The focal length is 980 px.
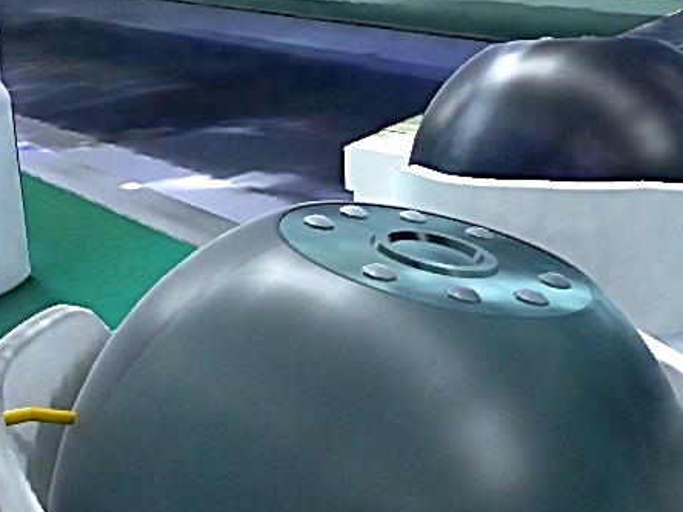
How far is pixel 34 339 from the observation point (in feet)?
0.379

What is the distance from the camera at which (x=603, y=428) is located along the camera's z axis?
9.2 centimetres

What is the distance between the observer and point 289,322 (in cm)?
9.3

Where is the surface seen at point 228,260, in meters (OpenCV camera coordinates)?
(-0.012, 0.000, 0.104)

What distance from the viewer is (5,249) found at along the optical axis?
43.5 cm

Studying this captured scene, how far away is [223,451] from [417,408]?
0.057ft

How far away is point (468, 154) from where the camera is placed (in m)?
0.194

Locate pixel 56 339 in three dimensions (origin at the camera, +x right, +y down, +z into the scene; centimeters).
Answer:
(-3.4, 1.0, 12.1)

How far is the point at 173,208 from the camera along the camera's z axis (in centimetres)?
53.5

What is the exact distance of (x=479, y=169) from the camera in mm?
192

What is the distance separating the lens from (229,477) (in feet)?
0.286

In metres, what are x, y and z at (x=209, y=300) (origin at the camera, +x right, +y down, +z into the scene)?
(-0.013, 0.004, 0.099)

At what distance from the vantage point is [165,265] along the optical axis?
0.464 metres
